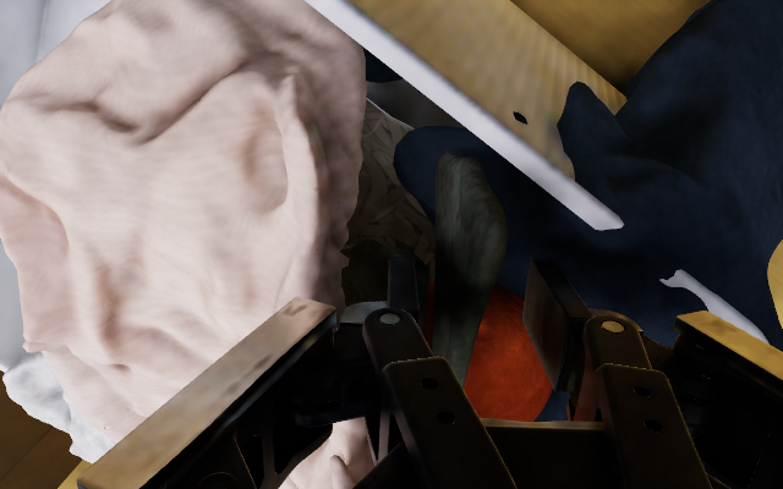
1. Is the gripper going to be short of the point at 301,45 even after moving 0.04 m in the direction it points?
no
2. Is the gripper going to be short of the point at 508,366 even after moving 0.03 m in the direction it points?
no
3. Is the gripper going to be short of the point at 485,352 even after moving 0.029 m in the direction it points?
no
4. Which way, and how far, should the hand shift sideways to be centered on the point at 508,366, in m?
Close to 0.019 m to the right.
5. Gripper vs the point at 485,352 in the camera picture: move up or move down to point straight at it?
It's down.
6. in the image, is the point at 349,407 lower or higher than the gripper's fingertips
In the image, the point at 349,407 appears lower than the gripper's fingertips.
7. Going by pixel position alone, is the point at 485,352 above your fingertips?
No.
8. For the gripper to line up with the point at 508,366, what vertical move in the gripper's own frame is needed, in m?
Around 0.040 m down, I think.
